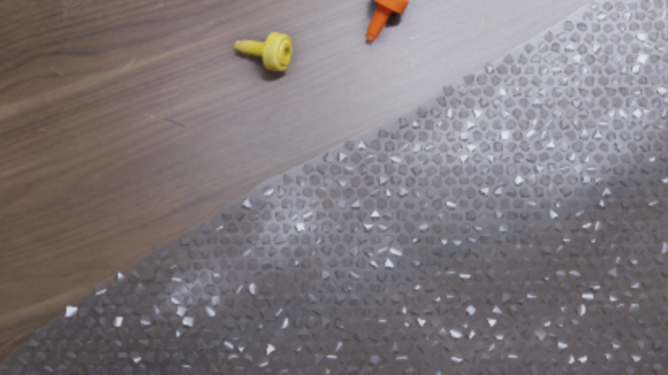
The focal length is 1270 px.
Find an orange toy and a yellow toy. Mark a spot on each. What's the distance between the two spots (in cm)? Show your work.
Orange toy: at (387, 5), depth ≈ 113.1 cm
Yellow toy: at (274, 47), depth ≈ 111.3 cm
Gap across the image ≈ 10.6 cm
Depth gap = 113.1 − 111.3 = 1.8 cm
Distance = √(gap across the image² + depth gap²) = √(10.6² + 1.8²) = 10.8 cm
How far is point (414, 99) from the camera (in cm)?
114.4
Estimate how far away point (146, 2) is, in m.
1.153
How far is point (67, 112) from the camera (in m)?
1.125
